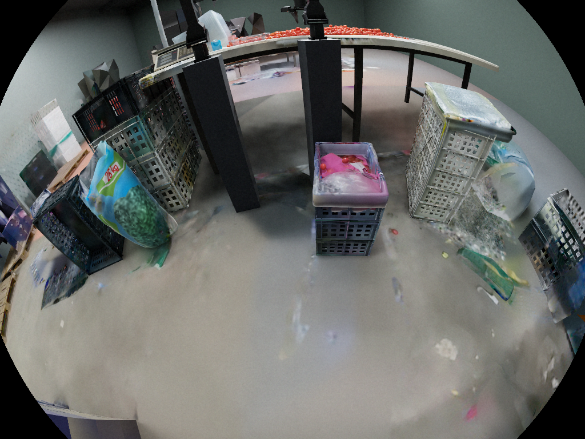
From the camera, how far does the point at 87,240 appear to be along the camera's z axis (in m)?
1.05

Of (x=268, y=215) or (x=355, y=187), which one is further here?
(x=268, y=215)

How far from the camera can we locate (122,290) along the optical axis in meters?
0.93

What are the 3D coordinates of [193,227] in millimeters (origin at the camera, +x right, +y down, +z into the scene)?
(-577, 45, 1168)

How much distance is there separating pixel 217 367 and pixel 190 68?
1.15 m

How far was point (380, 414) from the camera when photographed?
510 mm

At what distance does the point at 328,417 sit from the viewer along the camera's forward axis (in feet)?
1.76

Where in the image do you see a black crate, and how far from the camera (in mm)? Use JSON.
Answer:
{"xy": [108, 115], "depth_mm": 704}

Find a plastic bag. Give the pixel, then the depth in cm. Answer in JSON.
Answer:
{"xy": [141, 214], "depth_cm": 90.5}

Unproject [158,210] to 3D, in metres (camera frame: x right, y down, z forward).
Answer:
(-0.742, -0.049, 1.039)

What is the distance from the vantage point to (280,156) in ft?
4.91

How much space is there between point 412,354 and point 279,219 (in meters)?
0.90

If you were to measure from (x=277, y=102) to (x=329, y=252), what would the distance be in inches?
79.27

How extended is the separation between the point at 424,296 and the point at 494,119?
797 millimetres

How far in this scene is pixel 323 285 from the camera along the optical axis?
880mm

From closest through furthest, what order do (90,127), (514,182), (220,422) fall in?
1. (220,422)
2. (90,127)
3. (514,182)

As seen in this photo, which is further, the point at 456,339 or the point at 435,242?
the point at 435,242

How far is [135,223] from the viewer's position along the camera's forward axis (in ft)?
2.95

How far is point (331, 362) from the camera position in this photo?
26.59 inches
